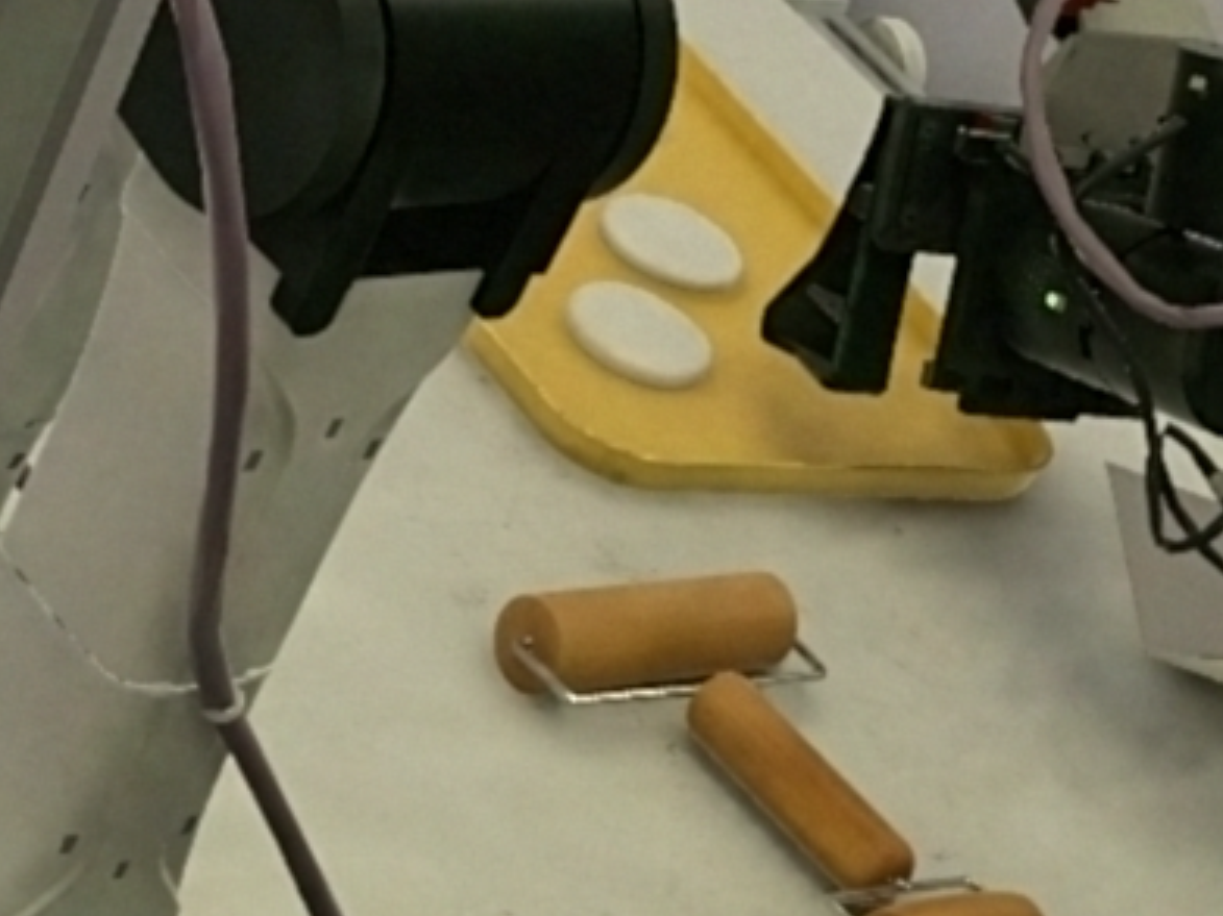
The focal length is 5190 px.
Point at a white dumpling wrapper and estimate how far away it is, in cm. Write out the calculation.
Pixel: (652, 245)
Opposite edges: (603, 210), (737, 277)
Size in the image = √((737 - 603)² + (277 - 210)²) = 150 px
Physical size ≈ 5.4 cm
Depth = focal length × physical size / size in the image = 5190 × 5.4 / 150 = 186.8 cm
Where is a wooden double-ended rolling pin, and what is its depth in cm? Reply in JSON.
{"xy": [855, 848], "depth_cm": 155.7}
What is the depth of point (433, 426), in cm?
171.0
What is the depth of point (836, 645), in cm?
170.2
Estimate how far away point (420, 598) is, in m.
1.615
